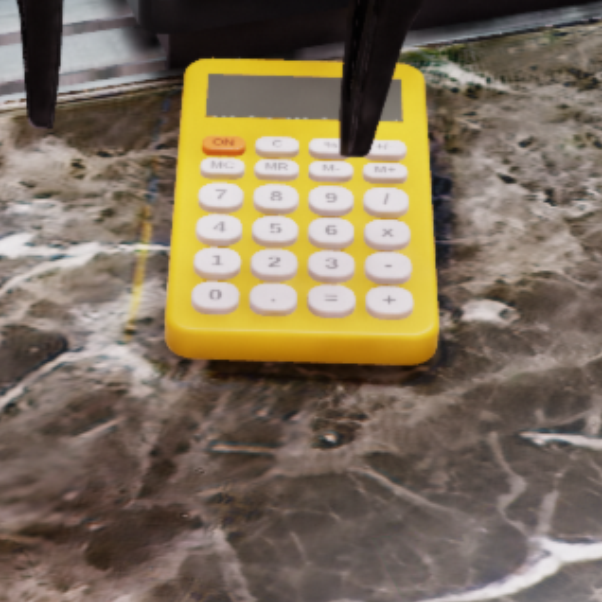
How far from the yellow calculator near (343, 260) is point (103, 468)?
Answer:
Straight line: 10.5 cm.
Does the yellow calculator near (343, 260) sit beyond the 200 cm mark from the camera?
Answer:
No.
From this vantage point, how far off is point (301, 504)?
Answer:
Roughly 65.6 cm from the viewpoint.
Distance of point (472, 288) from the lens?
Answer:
73.3 cm or so.
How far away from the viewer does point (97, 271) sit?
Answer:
Approximately 73.4 cm.
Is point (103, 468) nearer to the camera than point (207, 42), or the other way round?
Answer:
Closer: point (103, 468)
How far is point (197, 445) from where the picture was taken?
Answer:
67.4 cm from the camera.
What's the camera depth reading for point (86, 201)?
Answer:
It's roughly 76.2 cm from the lens.
